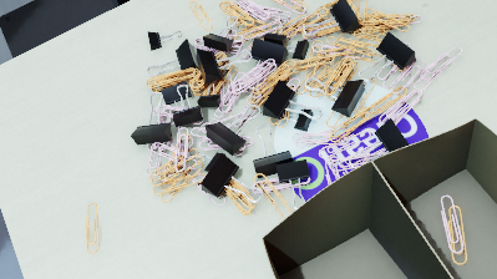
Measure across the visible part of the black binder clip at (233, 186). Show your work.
True size ≈ 4.5 cm
Opposite edges: (210, 170), (254, 202)
Size in the image = √((254 − 210)² + (202 − 170)²) = 54 px
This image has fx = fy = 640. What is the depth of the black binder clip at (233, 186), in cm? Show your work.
Depth = focal length × true size / size in the image = 640 × 4.5 / 54 = 53.3 cm
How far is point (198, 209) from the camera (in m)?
0.524
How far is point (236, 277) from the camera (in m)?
0.488
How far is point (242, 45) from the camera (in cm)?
59.9
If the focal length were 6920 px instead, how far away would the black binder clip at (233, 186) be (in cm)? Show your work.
Depth = focal length × true size / size in the image = 6920 × 4.5 / 54 = 576.7 cm
